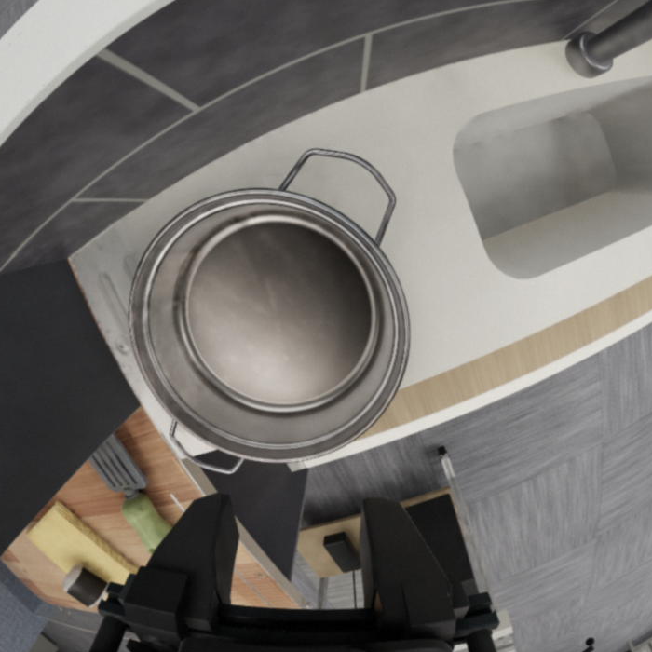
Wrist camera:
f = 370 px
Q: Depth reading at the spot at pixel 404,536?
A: 3.4 inches
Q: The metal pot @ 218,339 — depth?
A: 6.0 inches
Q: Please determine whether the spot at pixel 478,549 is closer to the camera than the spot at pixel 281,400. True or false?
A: false
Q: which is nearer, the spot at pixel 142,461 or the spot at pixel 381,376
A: the spot at pixel 381,376
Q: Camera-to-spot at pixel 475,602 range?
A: 2.7 inches
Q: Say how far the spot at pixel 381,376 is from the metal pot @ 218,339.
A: 2.8 inches
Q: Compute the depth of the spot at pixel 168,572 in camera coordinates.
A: 2.7 inches
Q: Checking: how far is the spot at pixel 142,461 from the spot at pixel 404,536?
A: 6.1 inches
